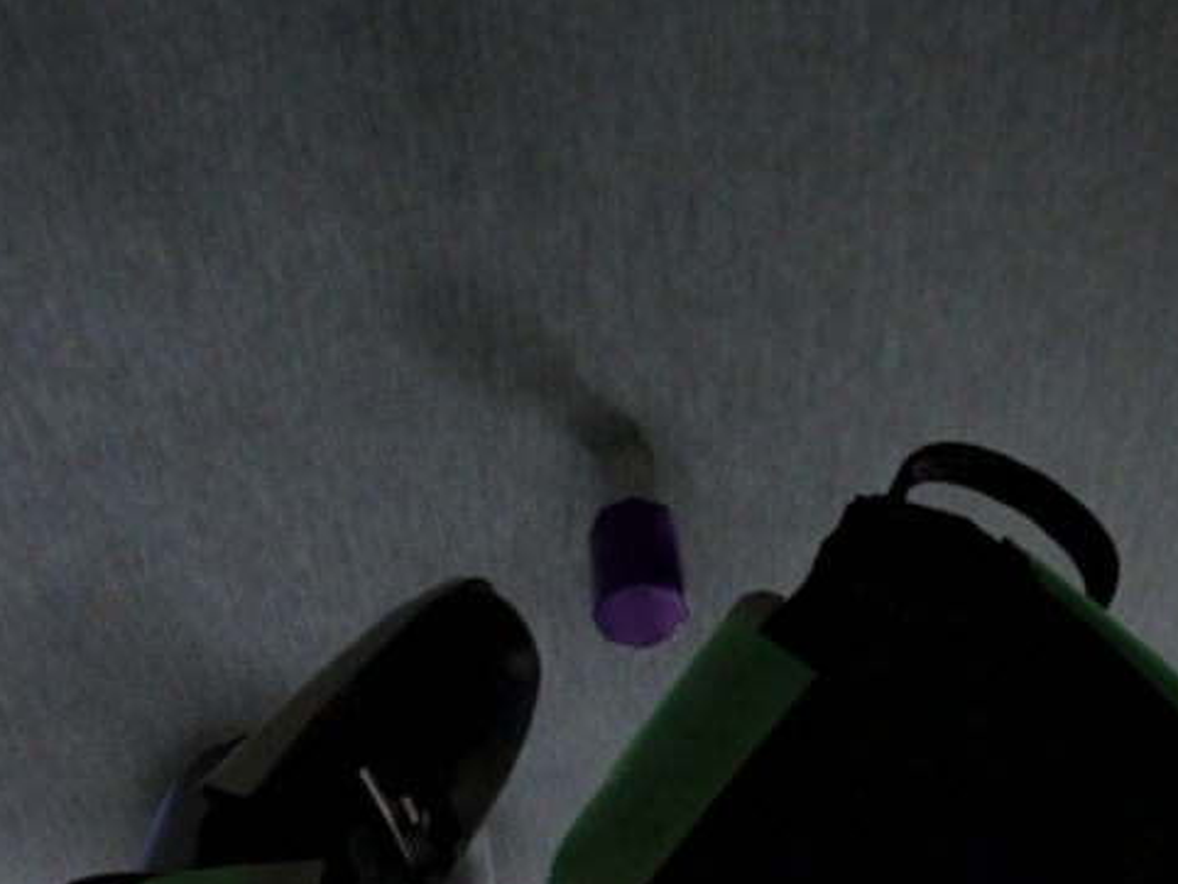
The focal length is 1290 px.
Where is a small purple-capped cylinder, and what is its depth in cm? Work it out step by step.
Position in the image: (645, 588)
Opposite edges: (588, 547), (680, 536)
Span in pixels = sqrt((680 - 588)**2 + (547 - 536)**2) = 93 px
Physical span ~ 1.6 cm
Distance from the camera = focal length * physical span / span in pixels = 1290 * 1.6 / 93 = 22.2 cm
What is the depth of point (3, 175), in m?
0.21
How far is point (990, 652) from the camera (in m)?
0.10
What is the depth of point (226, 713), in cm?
29.4
